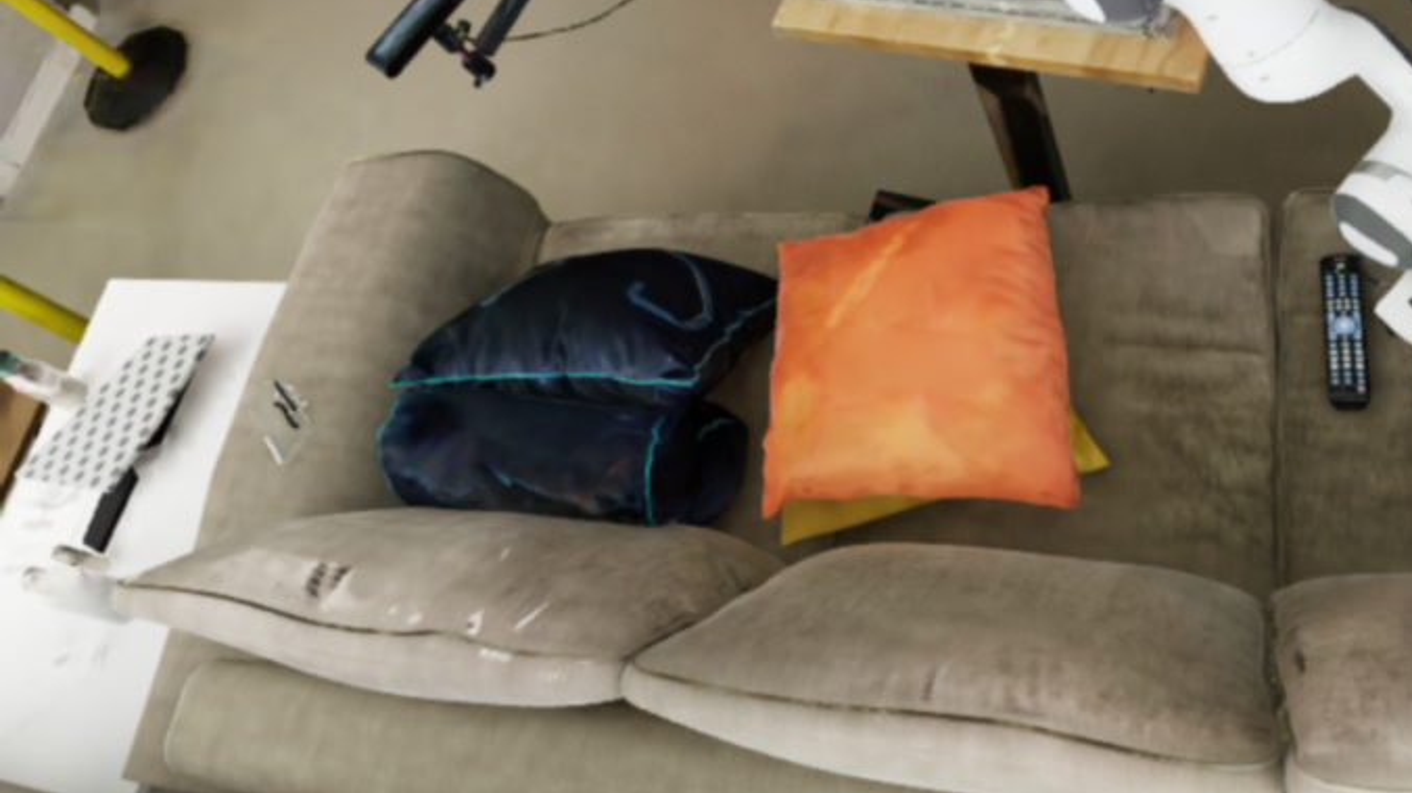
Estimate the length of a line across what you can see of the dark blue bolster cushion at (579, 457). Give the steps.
Actual size ~ 48.7 cm
Opposite edges: (376, 445), (745, 468)
Size in the image = sqrt((745 - 376)**2 + (468 - 445)**2) = 370 px
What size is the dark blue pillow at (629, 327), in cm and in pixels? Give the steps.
Actual size ~ 42.1 cm
Opposite edges: (461, 312), (762, 339)
Size in the image = sqrt((762 - 461)**2 + (339 - 312)**2) = 302 px
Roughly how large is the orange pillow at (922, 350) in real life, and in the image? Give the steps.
Actual size ~ 36.4 cm
Opposite edges: (775, 355), (1064, 346)
Size in the image = sqrt((1064 - 775)**2 + (355 - 346)**2) = 289 px
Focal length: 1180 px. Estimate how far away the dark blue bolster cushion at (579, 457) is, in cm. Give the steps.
Depth = focal length * actual size / size in the image = 1180 * 48.7 / 370 = 155.3 cm
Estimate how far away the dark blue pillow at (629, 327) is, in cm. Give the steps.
Depth = focal length * actual size / size in the image = 1180 * 42.1 / 302 = 164.5 cm
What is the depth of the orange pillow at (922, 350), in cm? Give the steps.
Depth = focal length * actual size / size in the image = 1180 * 36.4 / 289 = 148.6 cm
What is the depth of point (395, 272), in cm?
176.9
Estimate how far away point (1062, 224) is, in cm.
172.2
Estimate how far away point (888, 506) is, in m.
1.529
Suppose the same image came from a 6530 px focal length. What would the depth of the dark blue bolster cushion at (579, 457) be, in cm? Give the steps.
Depth = focal length * actual size / size in the image = 6530 * 48.7 / 370 = 859.5 cm
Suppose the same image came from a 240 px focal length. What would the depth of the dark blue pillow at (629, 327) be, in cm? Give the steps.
Depth = focal length * actual size / size in the image = 240 * 42.1 / 302 = 33.5 cm
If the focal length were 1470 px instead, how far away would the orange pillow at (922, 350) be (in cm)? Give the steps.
Depth = focal length * actual size / size in the image = 1470 * 36.4 / 289 = 185.1 cm
